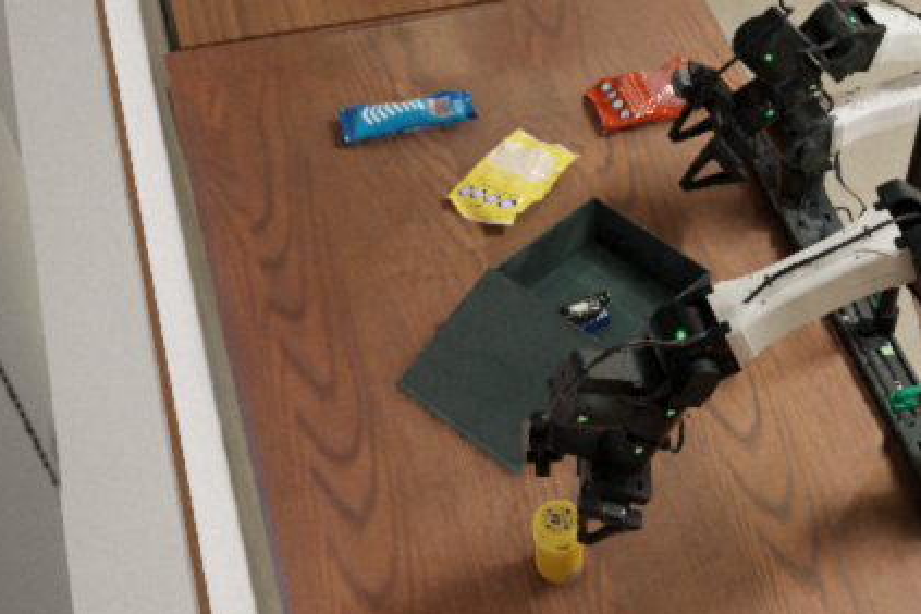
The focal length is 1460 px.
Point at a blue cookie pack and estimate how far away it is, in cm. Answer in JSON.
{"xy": [360, 123], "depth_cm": 198.5}
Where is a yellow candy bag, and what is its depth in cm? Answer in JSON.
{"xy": [506, 164], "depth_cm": 196.0}
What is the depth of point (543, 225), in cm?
193.1
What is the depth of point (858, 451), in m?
1.734
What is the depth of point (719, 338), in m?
1.293
